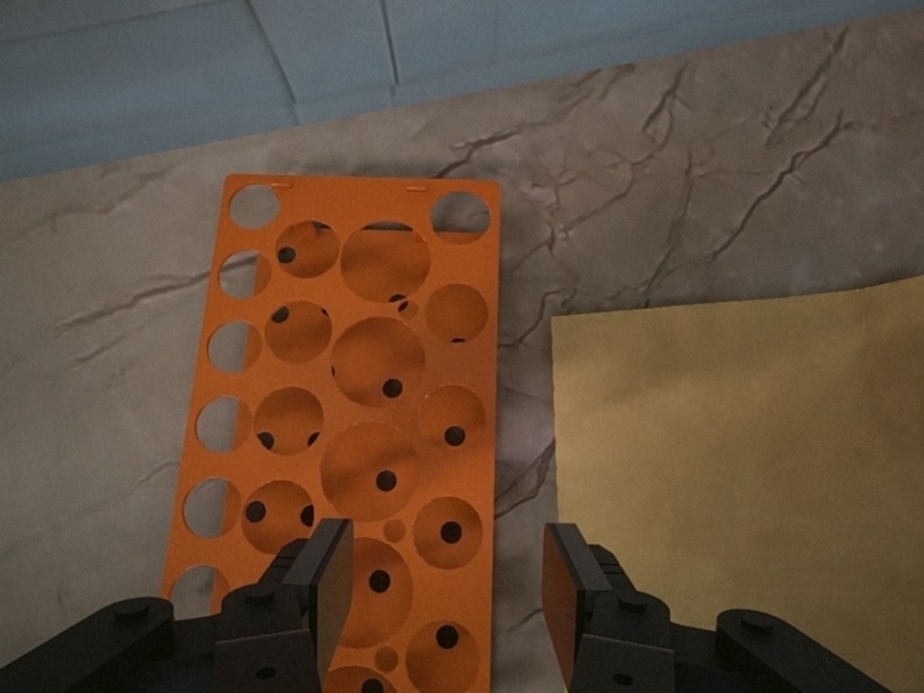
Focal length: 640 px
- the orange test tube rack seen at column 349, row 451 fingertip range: 10cm
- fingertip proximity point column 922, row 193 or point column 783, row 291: Point column 783, row 291
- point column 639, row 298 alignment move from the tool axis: Right by 8cm and up by 6cm
